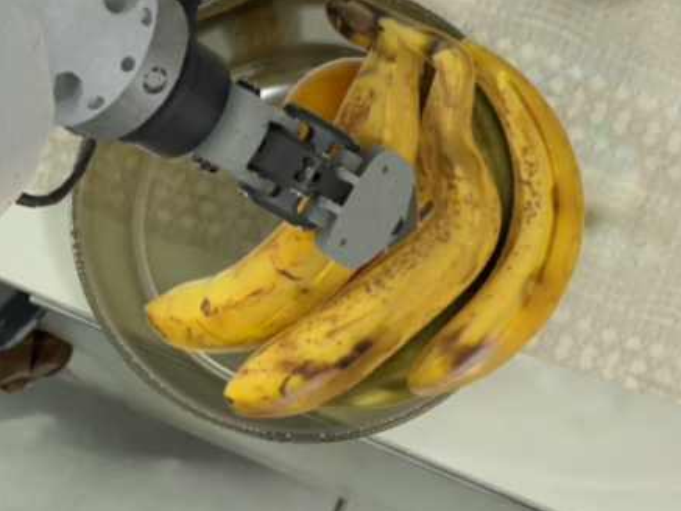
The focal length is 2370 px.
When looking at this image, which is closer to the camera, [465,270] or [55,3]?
[55,3]

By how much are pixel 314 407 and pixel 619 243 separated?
21.5cm

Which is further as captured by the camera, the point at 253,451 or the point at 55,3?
the point at 253,451

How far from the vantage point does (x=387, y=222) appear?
3.755 feet

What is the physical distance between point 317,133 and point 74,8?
165 millimetres

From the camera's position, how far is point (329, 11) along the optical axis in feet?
3.975

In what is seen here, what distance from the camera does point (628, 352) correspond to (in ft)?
4.244

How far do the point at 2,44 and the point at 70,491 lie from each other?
1.346 metres

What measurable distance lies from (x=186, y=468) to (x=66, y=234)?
92.0 centimetres

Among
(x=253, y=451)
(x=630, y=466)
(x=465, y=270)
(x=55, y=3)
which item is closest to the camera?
(x=55, y=3)

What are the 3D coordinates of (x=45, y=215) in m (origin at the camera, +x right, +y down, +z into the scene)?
(-0.163, -0.022, 1.312)

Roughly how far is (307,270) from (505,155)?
12.5 cm

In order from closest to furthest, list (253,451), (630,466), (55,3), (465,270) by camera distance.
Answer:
(55,3)
(465,270)
(630,466)
(253,451)

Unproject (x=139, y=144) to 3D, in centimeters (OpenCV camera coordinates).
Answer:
(-9.3, -5.1, 109.1)

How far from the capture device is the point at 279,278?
3.876 ft

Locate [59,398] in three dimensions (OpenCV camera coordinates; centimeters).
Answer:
(-26.3, 13.4, 221.8)

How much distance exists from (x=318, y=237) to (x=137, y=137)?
108mm

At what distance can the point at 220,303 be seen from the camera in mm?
1202

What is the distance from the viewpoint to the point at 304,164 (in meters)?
1.100

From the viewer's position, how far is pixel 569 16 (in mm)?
1327

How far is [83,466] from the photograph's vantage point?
2.207m

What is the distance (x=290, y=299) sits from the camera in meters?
1.184
